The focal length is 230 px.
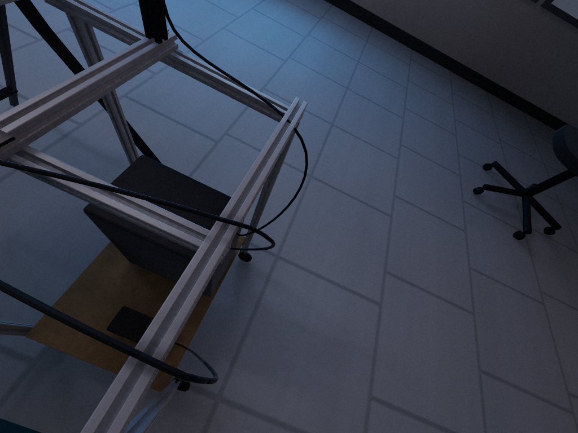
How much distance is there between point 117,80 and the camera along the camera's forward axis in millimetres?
279

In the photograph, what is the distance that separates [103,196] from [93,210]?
26.1 cm

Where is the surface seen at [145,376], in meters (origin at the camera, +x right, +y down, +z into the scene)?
(-0.094, 0.105, 0.153)

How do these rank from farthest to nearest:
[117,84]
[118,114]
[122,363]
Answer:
[122,363], [118,114], [117,84]

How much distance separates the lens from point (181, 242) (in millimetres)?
233

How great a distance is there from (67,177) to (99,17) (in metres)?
0.318

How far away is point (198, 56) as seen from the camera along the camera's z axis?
0.314m

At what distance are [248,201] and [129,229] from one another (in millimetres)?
304

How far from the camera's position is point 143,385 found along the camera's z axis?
0.151 metres

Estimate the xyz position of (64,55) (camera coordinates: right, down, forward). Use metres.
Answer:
(-0.662, -0.474, 0.689)

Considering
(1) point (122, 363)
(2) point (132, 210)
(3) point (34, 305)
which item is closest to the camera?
(3) point (34, 305)

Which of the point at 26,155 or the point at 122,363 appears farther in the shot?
the point at 122,363

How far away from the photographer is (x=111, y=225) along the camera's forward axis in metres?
0.421

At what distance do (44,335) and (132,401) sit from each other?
24.86 inches

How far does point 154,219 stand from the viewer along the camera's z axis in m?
0.223

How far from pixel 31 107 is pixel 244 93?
0.765ft

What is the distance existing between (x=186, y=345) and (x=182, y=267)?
0.262 m

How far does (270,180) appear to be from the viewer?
1.629 feet

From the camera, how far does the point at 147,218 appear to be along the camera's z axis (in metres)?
0.221

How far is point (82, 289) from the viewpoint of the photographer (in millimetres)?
601

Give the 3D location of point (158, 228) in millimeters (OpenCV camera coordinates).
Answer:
(-123, 11, 221)

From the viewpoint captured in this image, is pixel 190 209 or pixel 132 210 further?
pixel 132 210

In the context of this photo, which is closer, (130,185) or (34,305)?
(34,305)
